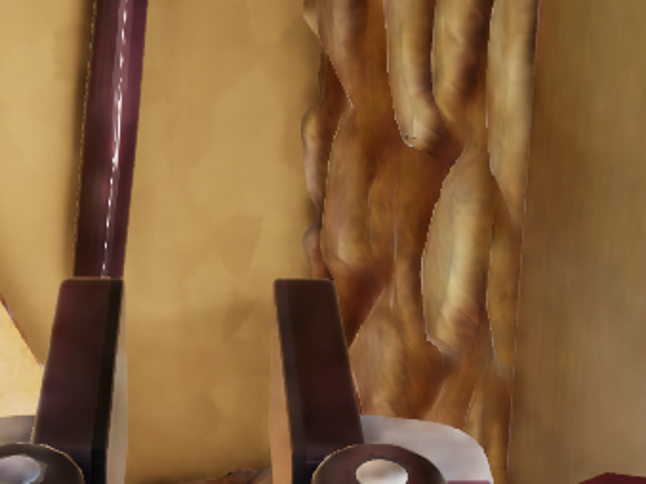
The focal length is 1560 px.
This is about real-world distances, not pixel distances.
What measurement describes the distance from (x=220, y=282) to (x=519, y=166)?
0.080 metres

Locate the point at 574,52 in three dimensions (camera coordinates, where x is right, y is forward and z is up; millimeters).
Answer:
(31, 199, 24)

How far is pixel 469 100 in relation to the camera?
229 millimetres

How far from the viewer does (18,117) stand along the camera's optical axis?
25.4 centimetres

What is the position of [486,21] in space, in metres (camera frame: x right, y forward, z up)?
(0.023, 0.222, 0.031)

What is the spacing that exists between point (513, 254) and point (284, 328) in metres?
0.069

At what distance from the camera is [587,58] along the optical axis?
0.196m

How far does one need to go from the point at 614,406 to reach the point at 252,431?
0.107 m

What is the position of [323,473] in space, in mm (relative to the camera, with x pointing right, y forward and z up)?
(0, 136, -20)

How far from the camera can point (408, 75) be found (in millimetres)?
237

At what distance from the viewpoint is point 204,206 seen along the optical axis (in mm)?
273

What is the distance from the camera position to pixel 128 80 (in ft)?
0.818

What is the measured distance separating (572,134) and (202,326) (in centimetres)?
10.1

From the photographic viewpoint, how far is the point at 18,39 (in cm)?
24.9

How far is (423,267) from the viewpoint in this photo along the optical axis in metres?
0.243

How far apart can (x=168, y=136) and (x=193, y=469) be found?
0.221 feet

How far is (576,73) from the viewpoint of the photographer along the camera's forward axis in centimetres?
19.9
